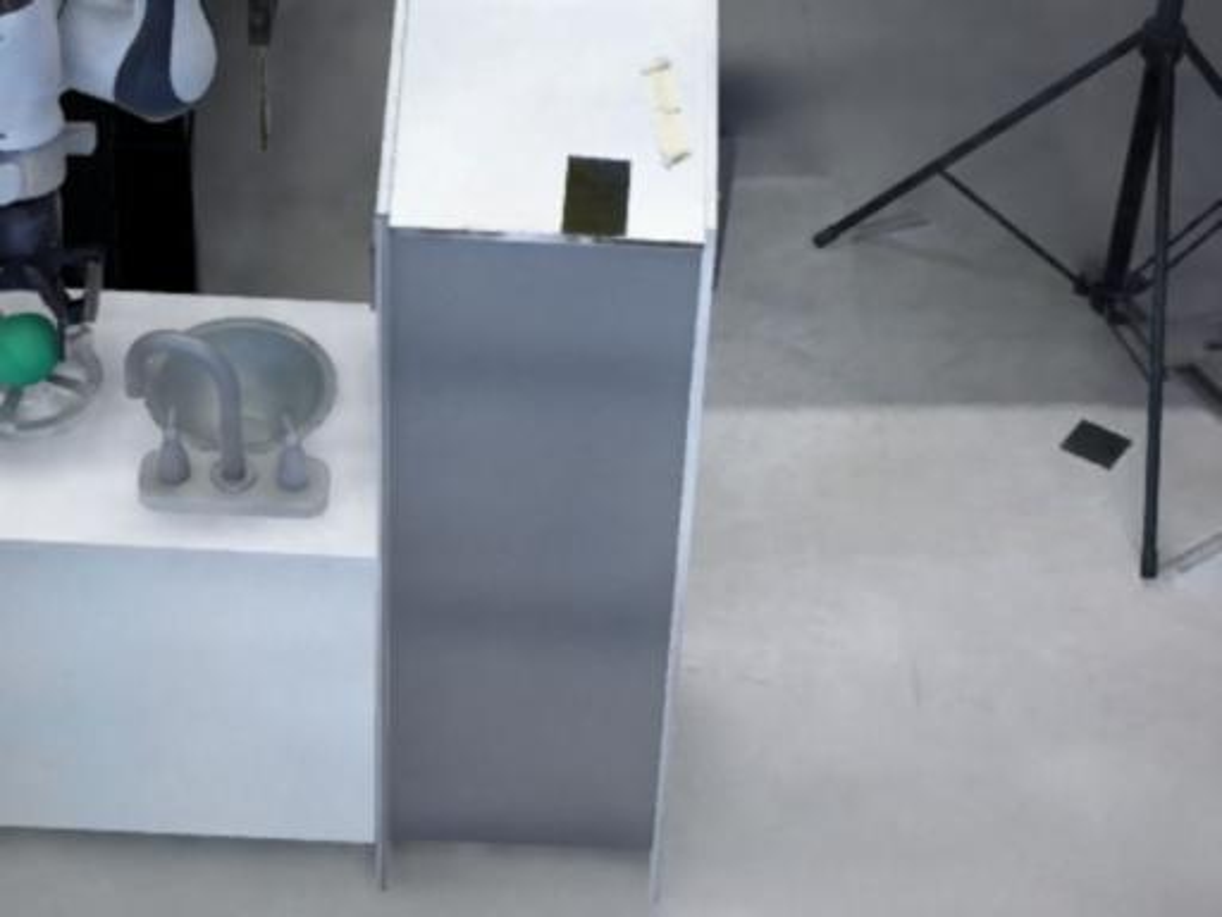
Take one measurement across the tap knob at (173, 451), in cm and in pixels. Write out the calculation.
Actual size ≈ 6.3 cm
Edge pixels: (173, 408), (173, 484)
Apparent size = 484 − 408 = 76 px
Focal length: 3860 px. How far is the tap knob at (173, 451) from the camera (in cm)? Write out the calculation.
Distance = focal length × actual size / apparent size = 3860 × 6.3 / 76 = 320.0 cm
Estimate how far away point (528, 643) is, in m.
3.267
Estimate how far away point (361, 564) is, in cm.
318.3
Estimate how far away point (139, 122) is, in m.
3.569
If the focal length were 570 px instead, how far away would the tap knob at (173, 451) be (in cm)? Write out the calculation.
Distance = focal length × actual size / apparent size = 570 × 6.3 / 76 = 47.2 cm
